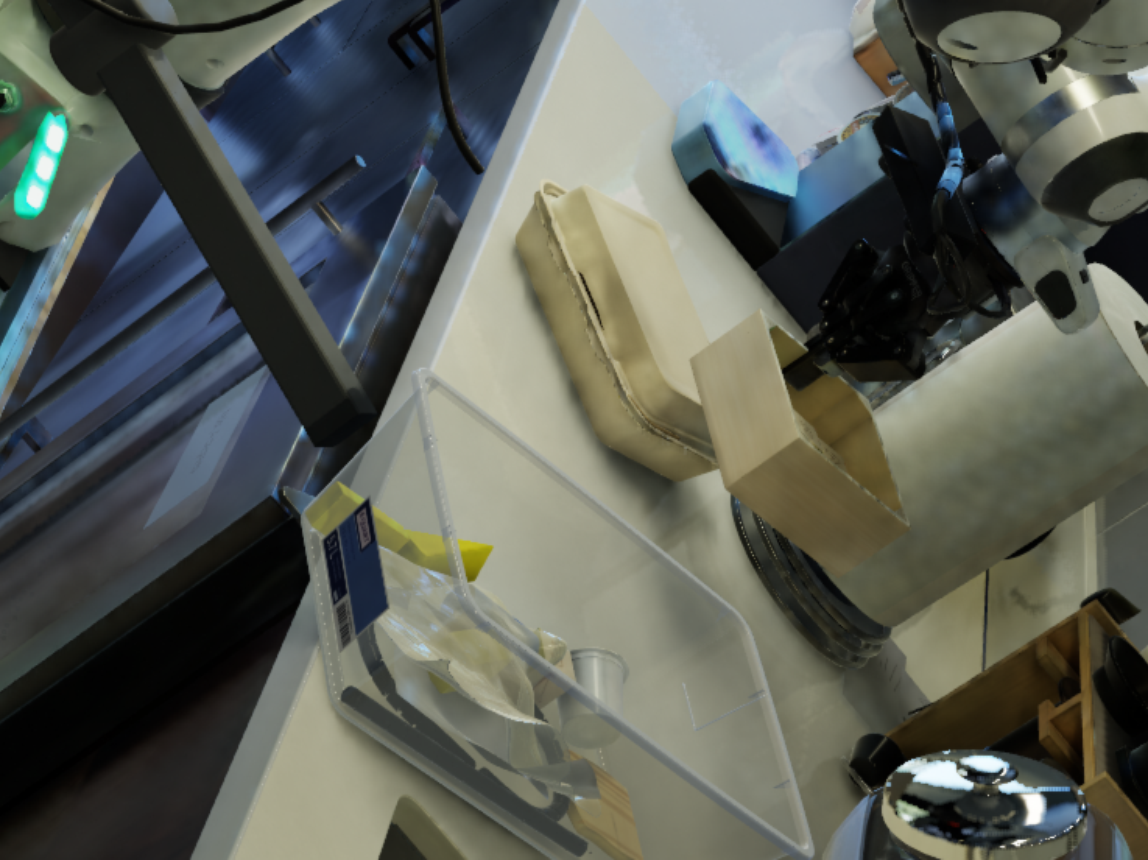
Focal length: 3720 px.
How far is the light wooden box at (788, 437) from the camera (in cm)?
253.4
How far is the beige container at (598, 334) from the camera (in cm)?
269.1
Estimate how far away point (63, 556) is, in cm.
261.5
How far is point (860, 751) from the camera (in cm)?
263.4
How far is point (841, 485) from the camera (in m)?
2.490
